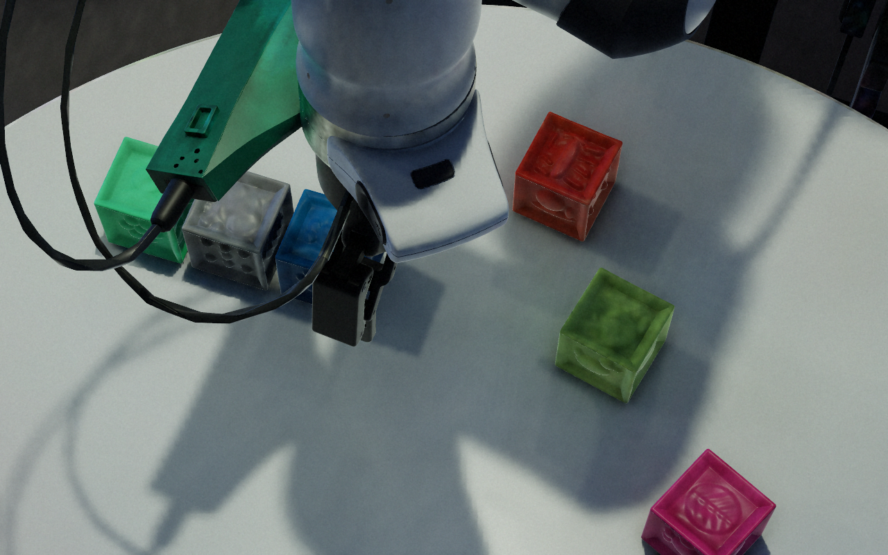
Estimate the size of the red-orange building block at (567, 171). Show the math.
Actual span ≈ 7.3 cm
Opposite edges: (544, 224), (587, 127)
Span in pixels = √((587 - 544)² + (224 - 127)²) = 106 px
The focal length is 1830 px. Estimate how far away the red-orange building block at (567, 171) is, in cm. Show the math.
Depth = focal length · actual span / span in pixels = 1830 · 7.3 / 106 = 126.0 cm
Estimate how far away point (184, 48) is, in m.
1.285
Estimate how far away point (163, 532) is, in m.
1.125
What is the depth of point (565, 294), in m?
1.201
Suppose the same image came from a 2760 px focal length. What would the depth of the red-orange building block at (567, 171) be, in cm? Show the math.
Depth = focal length · actual span / span in pixels = 2760 · 7.3 / 106 = 190.1 cm
